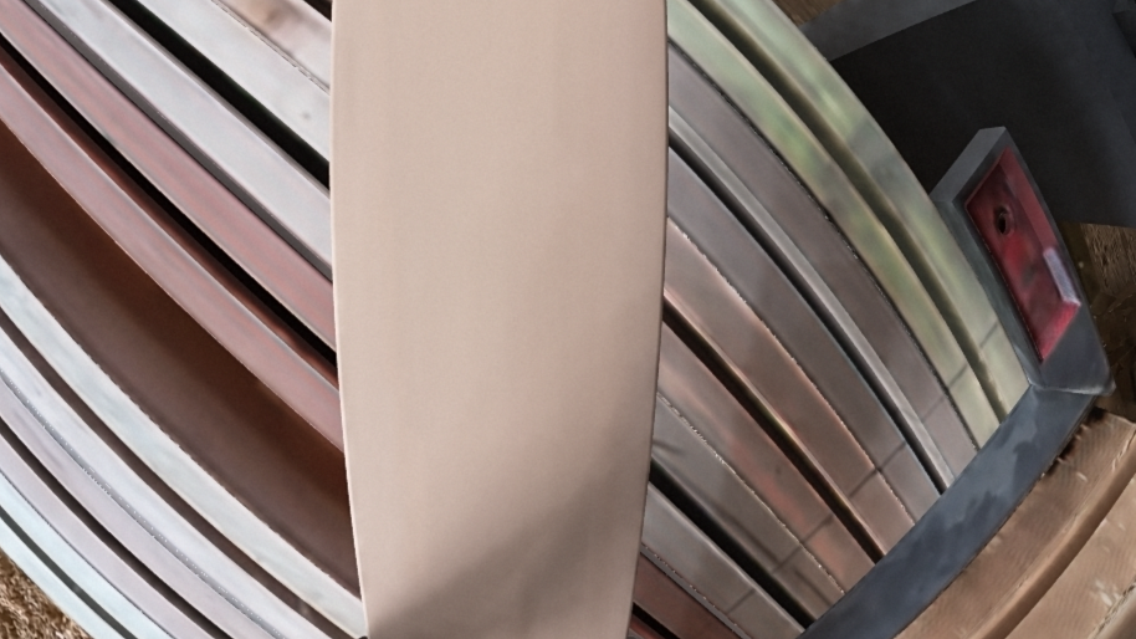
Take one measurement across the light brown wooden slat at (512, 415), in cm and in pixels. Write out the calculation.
Actual size ≈ 5.3 cm
Edges: (342, 415), (655, 415)
Size in pixels = 655 − 342 = 313 px
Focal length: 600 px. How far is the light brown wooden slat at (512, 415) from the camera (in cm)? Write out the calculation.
Distance from the camera = focal length × actual size / size in pixels = 600 × 5.3 / 313 = 10.2 cm
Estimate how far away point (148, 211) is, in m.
0.154
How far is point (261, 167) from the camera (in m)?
0.150
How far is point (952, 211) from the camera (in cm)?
14.5
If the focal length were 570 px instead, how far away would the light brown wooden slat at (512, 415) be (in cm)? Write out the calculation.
Distance from the camera = focal length × actual size / size in pixels = 570 × 5.3 / 313 = 9.7 cm
